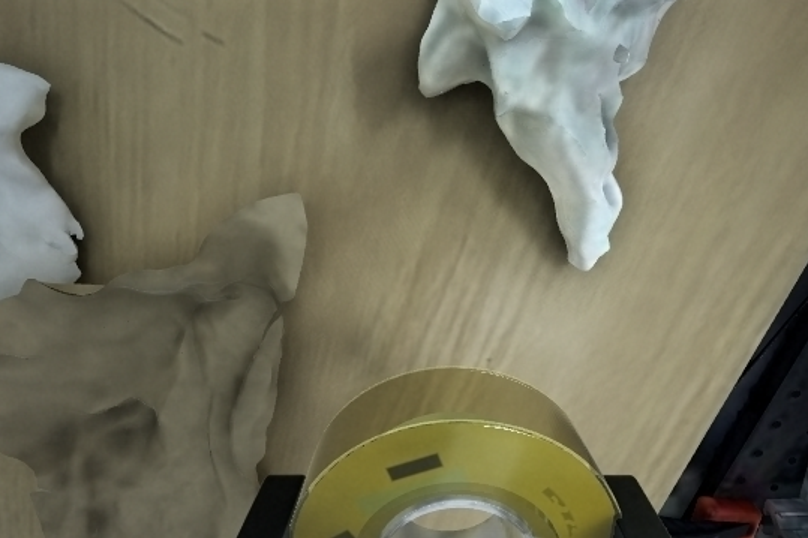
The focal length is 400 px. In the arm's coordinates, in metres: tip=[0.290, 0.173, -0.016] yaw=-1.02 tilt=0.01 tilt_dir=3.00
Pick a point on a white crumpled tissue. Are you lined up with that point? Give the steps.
White crumpled tissue: at (552, 54)
Spot straight below the gripper: (440, 324)
Error right in the picture ≈ 0.024 m
Error up in the picture ≈ 0.087 m
Picture right, in the arm's axes = (cos(yaw), sin(yaw)) = (cos(-1.02), sin(-1.02)) = (0.523, -0.852)
Picture up, in the arm's axes = (-sin(yaw), cos(yaw)) = (0.852, 0.523)
Move = error right · picture right + error up · picture up = 0.024 · (0.523, -0.852) + 0.087 · (0.852, 0.523) = (0.087, 0.025) m
Goal = tip + move = (0.290, 0.173) + (0.087, 0.025) = (0.377, 0.198) m
Distance to move = √(0.087² + 0.025²) = 0.091 m
Lined up (within 0.02 m)? 0.091 ≥ 0.02, so no
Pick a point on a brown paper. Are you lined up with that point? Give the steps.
Brown paper: at (150, 400)
Spot straight below the gripper: (440, 324)
Error right in the picture ≈ -0.108 m
Error up in the picture ≈ -0.024 m
Picture right, in the arm's axes = (cos(yaw), sin(yaw)) = (cos(-1.02), sin(-1.02)) = (0.523, -0.852)
Picture up, in the arm's axes = (-sin(yaw), cos(yaw)) = (0.852, 0.523)
Move = error right · picture right + error up · picture up = -0.108 · (0.523, -0.852) + (-0.024) · (0.852, 0.523) = (-0.077, 0.079) m
Goal = tip + move = (0.290, 0.173) + (-0.077, 0.079) = (0.213, 0.252) m
Distance to move = √((-0.077)² + 0.079²) = 0.110 m
Lined up (within 0.02 m)? 0.110 ≥ 0.02, so no
